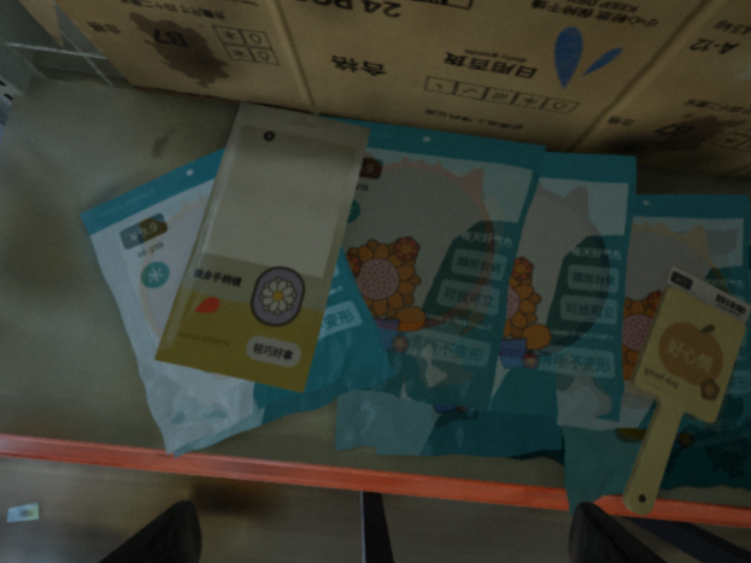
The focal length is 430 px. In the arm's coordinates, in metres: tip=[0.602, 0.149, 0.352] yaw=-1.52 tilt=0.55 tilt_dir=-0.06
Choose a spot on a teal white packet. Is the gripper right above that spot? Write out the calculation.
Teal white packet: at (136, 235)
Going straight down, the gripper lands at: (364, 405)
Gap right in the picture ≈ -0.186 m
Gap up in the picture ≈ 0.138 m
Picture right, in the arm's axes = (cos(yaw), sin(yaw)) = (cos(-1.52), sin(-1.52)) = (0.051, -0.999)
Picture up, in the arm's axes = (-sin(yaw), cos(yaw)) = (0.999, 0.051)
Move = gap right * picture right + gap up * picture up = -0.186 * (0.051, -0.999) + 0.138 * (0.999, 0.051) = (0.128, 0.193) m
New position = tip + move = (0.602, 0.149) + (0.128, 0.193) = (0.730, 0.342) m
Distance to move = sqrt(0.128^2 + 0.193^2) = 0.232 m
Lined up (within 0.02 m)? 0.232 >= 0.02, so no
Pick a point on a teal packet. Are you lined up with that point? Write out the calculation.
Teal packet: at (597, 473)
Going straight down, the gripper lands at: (364, 405)
Gap right in the picture ≈ 0.183 m
Gap up in the picture ≈ -0.050 m
Picture right, in the arm's axes = (cos(yaw), sin(yaw)) = (cos(-1.52), sin(-1.52)) = (0.051, -0.999)
Picture up, in the arm's axes = (-sin(yaw), cos(yaw)) = (0.999, 0.051)
Move = gap right * picture right + gap up * picture up = 0.183 * (0.051, -0.999) + (-0.050) * (0.999, 0.051) = (-0.041, -0.185) m
New position = tip + move = (0.602, 0.149) + (-0.041, -0.185) = (0.561, -0.036) m
Distance to move = sqrt((-0.041)^2 + (-0.185)^2) = 0.189 m
Lined up (within 0.02 m)? 0.189 >= 0.02, so no
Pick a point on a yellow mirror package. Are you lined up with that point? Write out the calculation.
Yellow mirror package: at (274, 294)
Going straight down, the gripper lands at: (364, 405)
Gap right in the picture ≈ -0.072 m
Gap up in the picture ≈ 0.088 m
Picture right, in the arm's axes = (cos(yaw), sin(yaw)) = (cos(-1.52), sin(-1.52)) = (0.051, -0.999)
Picture up, in the arm's axes = (-sin(yaw), cos(yaw)) = (0.999, 0.051)
Move = gap right * picture right + gap up * picture up = -0.072 * (0.051, -0.999) + 0.088 * (0.999, 0.051) = (0.084, 0.076) m
New position = tip + move = (0.602, 0.149) + (0.084, 0.076) = (0.686, 0.225) m
Distance to move = sqrt(0.084^2 + 0.076^2) = 0.113 m
Lined up (within 0.02 m)? 0.113 >= 0.02, so no
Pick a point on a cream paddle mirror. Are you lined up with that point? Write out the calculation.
Cream paddle mirror: at (711, 339)
Going straight down, the gripper lands at: (364, 405)
Gap right in the picture ≈ 0.286 m
Gap up in the picture ≈ 0.055 m
Picture right, in the arm's axes = (cos(yaw), sin(yaw)) = (cos(-1.52), sin(-1.52)) = (0.051, -0.999)
Picture up, in the arm's axes = (-sin(yaw), cos(yaw)) = (0.999, 0.051)
Move = gap right * picture right + gap up * picture up = 0.286 * (0.051, -0.999) + 0.055 * (0.999, 0.051) = (0.070, -0.283) m
New position = tip + move = (0.602, 0.149) + (0.070, -0.283) = (0.672, -0.134) m
Distance to move = sqrt(0.070^2 + (-0.283)^2) = 0.292 m
Lined up (within 0.02 m)? 0.292 >= 0.02, so no
